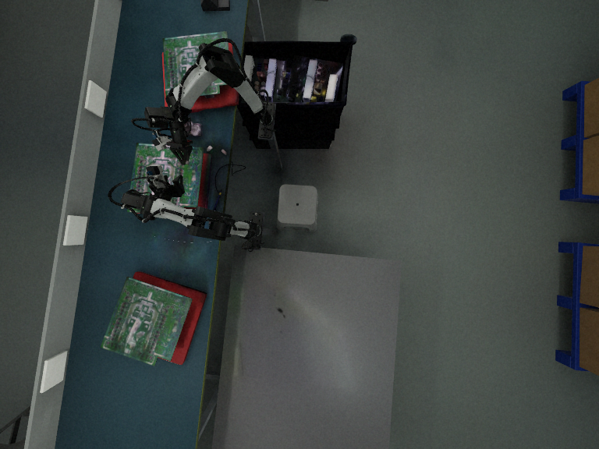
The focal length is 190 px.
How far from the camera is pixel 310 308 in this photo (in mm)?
1279

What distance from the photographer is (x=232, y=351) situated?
4.144 ft

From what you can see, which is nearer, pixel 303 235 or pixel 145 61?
pixel 145 61

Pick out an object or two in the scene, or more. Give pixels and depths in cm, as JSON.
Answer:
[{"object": "dark circuit boards", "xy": [313, 77], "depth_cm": 123.1}, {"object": "circuit board", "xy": [156, 332], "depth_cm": 92.0}, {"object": "stool", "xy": [302, 193], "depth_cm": 136.1}, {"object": "black plastic crate", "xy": [295, 121], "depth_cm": 138.7}]

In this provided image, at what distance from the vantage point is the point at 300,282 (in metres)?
1.287

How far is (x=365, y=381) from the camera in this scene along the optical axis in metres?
1.257

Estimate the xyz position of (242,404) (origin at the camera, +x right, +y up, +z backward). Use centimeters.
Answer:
(-37.2, -118.3, -124.7)

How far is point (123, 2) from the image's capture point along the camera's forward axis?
3.609 feet

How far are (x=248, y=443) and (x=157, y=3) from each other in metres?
2.762

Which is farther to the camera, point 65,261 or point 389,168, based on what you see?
point 389,168

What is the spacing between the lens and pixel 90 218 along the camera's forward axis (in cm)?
103.7

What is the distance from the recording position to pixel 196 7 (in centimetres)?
110.0

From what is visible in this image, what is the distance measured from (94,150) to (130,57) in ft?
1.882

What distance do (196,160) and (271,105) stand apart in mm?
506

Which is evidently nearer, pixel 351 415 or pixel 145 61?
pixel 145 61

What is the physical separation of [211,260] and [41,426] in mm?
1104

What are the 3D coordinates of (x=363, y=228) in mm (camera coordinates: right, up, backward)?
(614, -41, -1807)

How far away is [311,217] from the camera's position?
1.353 metres
